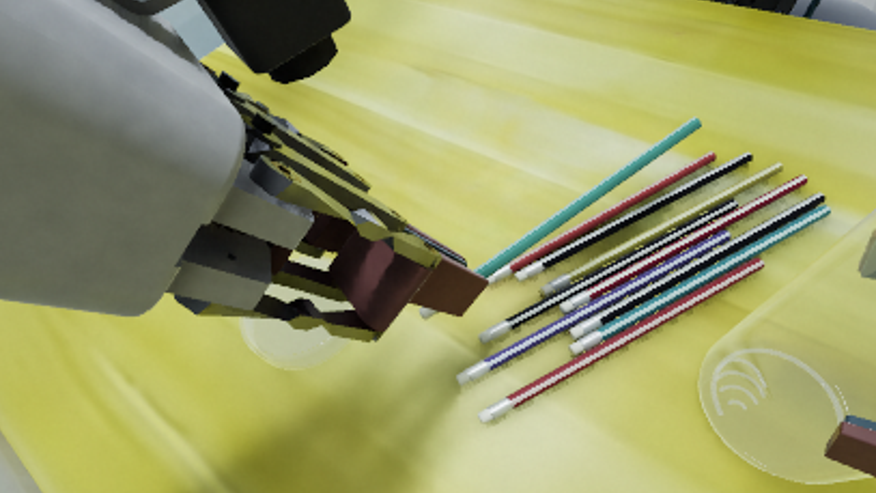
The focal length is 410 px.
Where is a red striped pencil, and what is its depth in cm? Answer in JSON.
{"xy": [799, 181], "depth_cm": 25.4}
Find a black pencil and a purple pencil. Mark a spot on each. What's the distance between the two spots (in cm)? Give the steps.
Black pencil: pixel (655, 287), depth: about 22.8 cm
Purple pencil: pixel (674, 265), depth: about 23.4 cm
Difference across the image: about 1.9 cm
Depth difference = 23.4 - 22.8 = 0.6 cm
Total distance = sqrt(difference across the image^2 + depth difference^2) = sqrt(1.9^2 + 0.6^2) = 2.0 cm
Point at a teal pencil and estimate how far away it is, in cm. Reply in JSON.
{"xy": [629, 166], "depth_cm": 20.7}
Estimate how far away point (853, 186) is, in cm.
25.7
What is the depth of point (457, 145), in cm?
31.7
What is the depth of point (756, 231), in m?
0.24
